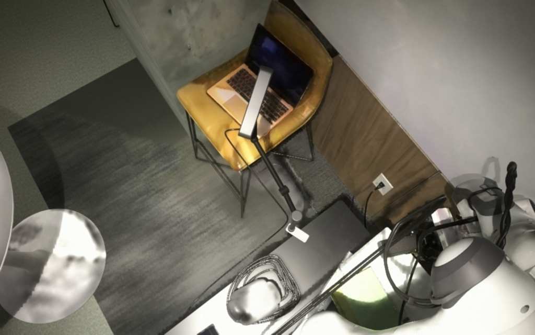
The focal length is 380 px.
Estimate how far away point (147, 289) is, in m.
2.035
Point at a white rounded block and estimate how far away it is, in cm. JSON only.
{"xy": [264, 294], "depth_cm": 106.0}
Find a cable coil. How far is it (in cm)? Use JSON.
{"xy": [265, 259], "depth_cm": 117.0}
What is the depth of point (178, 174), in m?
2.237
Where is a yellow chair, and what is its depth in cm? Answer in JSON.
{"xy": [311, 47], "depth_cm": 135.6}
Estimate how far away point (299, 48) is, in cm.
140.8
